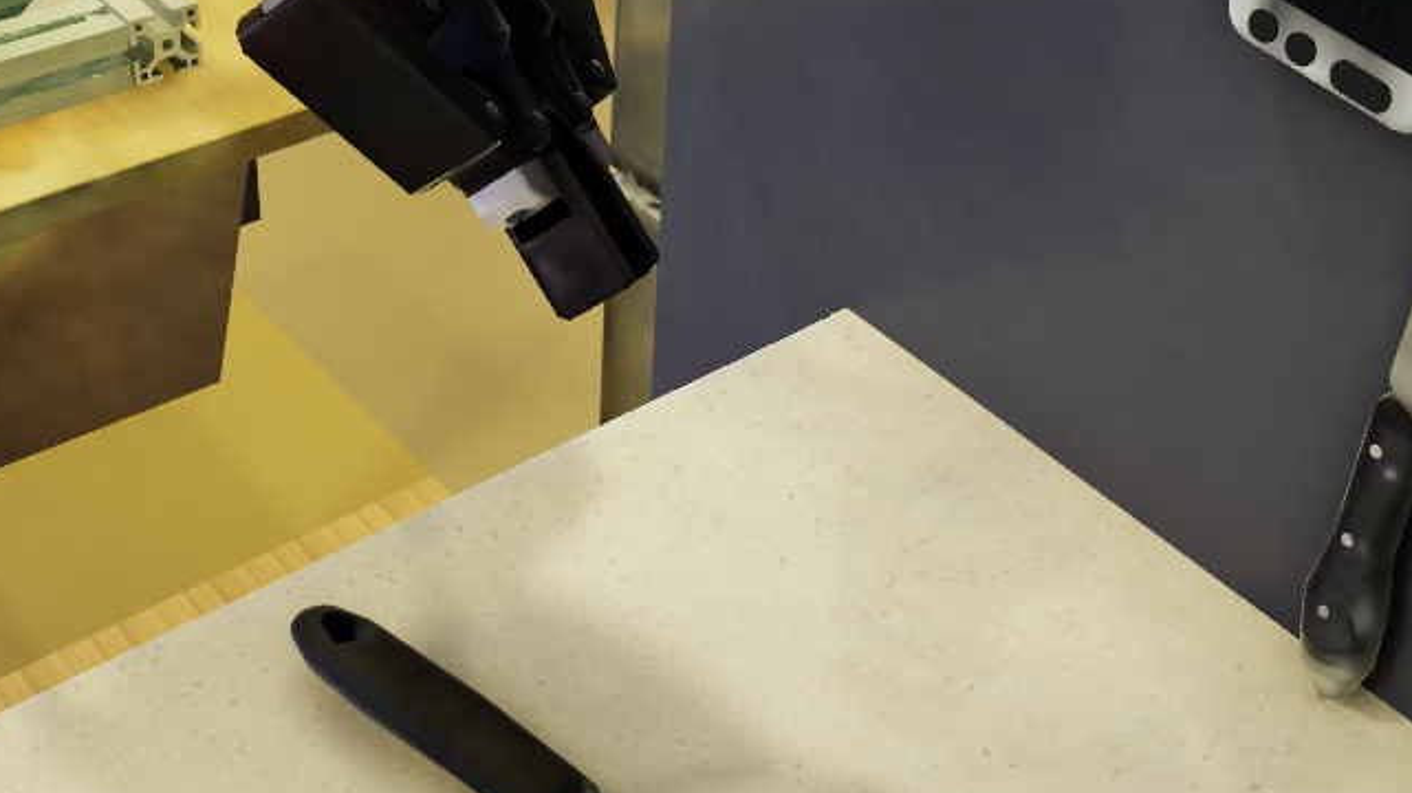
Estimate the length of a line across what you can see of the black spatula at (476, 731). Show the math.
True size ≈ 2.7 cm
Opposite edges: (447, 772), (496, 704)
Size in pixels = √((496 − 447)² + (772 − 704)²) = 84 px
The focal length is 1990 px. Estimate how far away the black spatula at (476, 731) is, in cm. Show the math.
Distance = focal length × true size / size in pixels = 1990 × 2.7 / 84 = 64.0 cm
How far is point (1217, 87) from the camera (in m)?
0.68
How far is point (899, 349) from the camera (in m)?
0.86
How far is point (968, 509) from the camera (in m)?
0.78
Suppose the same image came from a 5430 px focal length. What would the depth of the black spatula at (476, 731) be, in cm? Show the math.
Distance = focal length × true size / size in pixels = 5430 × 2.7 / 84 = 174.5 cm
